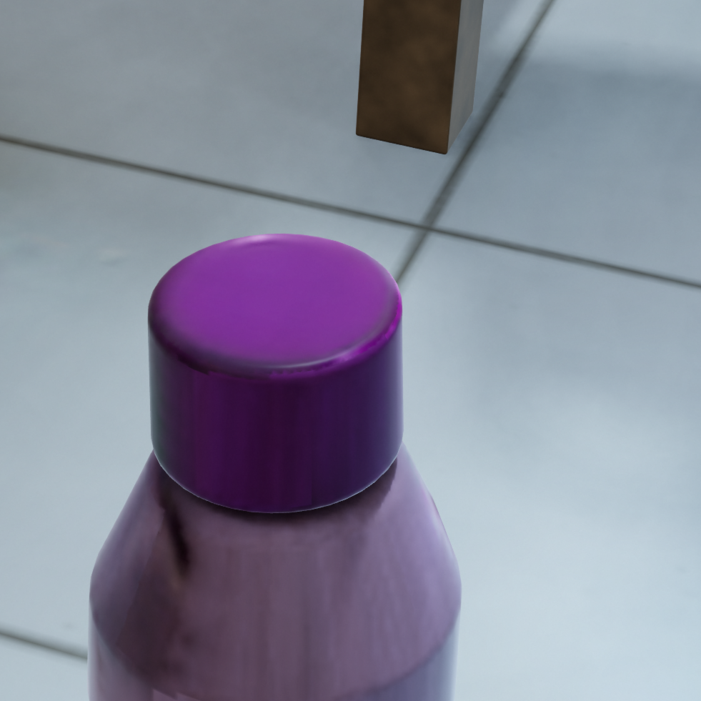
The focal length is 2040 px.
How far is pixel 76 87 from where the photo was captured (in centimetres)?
100.2

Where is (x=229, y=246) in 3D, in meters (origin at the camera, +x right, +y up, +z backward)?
(-0.026, 0.022, -0.438)

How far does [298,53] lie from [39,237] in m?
0.213

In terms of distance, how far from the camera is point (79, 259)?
0.879 m

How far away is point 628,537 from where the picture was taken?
74.9 centimetres

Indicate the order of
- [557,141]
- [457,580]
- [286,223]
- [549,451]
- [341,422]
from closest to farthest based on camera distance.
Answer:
[341,422], [457,580], [549,451], [286,223], [557,141]

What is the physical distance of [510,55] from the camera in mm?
1053

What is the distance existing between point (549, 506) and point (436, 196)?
22.1 centimetres

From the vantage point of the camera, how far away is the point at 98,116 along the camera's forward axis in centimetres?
98.0

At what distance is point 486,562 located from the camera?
2.407 feet

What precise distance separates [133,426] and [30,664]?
0.132 meters

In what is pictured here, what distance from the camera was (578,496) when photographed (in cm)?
76.7

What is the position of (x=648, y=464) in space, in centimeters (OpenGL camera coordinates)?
(11.4, -4.4, -78.4)

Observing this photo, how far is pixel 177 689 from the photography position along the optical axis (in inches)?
17.13

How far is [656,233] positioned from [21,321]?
0.288 meters

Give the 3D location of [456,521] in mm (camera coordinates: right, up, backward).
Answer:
(39, -63, -751)

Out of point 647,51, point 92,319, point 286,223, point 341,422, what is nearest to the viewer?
point 341,422

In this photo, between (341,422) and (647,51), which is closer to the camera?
(341,422)

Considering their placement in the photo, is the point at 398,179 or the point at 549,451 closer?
the point at 549,451

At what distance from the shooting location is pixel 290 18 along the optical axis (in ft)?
3.523

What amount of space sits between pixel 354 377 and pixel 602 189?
559 millimetres

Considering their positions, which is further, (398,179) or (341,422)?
(398,179)

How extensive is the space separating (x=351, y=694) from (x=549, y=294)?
18.06 inches
